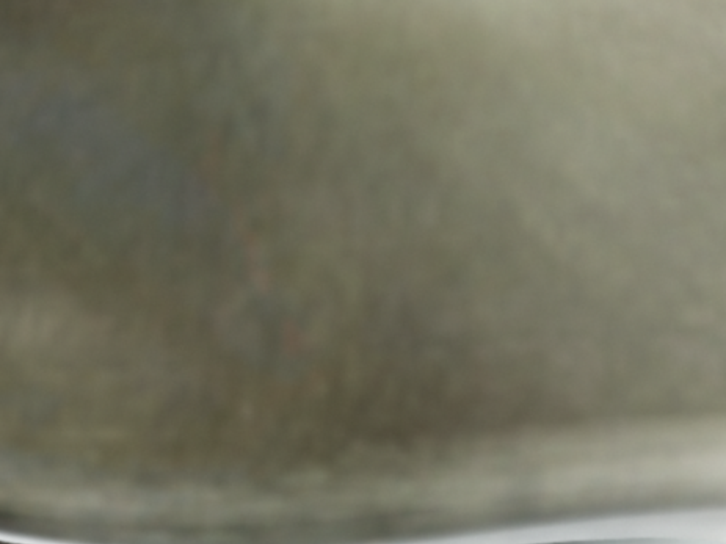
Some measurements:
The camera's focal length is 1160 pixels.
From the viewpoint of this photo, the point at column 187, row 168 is 0.05m away.
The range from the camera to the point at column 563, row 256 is 0.05m.
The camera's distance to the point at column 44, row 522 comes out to 0.05m.
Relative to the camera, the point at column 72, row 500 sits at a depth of 0.05m.
